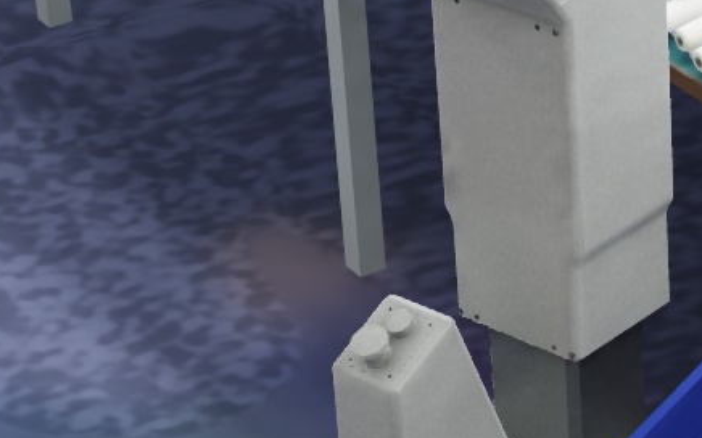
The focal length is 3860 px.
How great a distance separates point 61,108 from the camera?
18.816ft

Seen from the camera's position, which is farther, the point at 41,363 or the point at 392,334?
the point at 41,363

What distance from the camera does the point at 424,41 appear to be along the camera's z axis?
19.175 ft

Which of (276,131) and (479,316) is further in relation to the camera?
(276,131)

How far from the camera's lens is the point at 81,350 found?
511.9 centimetres

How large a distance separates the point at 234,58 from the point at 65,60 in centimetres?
26.1

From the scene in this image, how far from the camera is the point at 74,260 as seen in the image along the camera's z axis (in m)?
5.333

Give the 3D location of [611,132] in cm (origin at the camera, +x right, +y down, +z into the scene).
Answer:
(25.9, -8.6, 383.8)

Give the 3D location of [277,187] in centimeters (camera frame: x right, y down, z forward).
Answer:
(-10.4, -4.5, 547.3)

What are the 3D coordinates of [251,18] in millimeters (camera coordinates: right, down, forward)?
(-153, -309, 5955)

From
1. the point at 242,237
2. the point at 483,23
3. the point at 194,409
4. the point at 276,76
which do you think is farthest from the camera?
the point at 276,76

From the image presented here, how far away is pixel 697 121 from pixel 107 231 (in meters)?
0.870

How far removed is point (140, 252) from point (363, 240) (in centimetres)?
33.3

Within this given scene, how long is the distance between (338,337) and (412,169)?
463 mm

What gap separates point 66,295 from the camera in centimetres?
524.9

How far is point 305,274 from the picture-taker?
206.76 inches

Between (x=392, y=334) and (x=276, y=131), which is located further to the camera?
(x=276, y=131)

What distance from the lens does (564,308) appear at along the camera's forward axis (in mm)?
3907

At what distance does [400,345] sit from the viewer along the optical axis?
3817 mm

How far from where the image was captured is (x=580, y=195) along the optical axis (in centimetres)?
383.2

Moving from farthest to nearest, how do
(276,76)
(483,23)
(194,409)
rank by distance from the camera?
(276,76), (194,409), (483,23)

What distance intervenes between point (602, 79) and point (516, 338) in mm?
341

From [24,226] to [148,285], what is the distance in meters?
0.264
